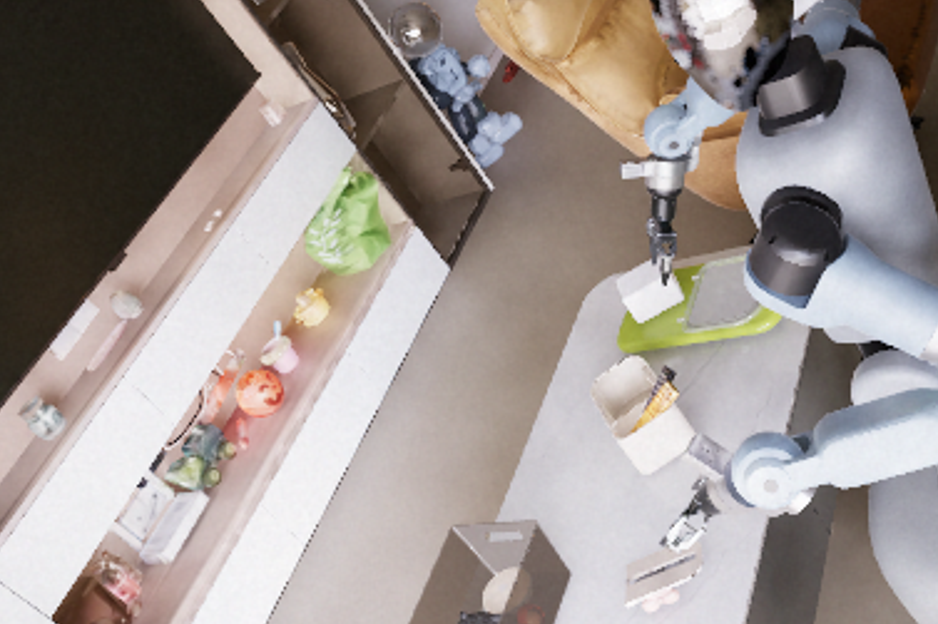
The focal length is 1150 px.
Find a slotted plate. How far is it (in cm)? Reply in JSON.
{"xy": [658, 595], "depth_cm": 185.8}
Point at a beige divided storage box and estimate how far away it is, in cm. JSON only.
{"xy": [620, 381], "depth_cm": 225.1}
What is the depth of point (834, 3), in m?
1.793
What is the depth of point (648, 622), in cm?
187.1
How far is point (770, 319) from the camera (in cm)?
219.2
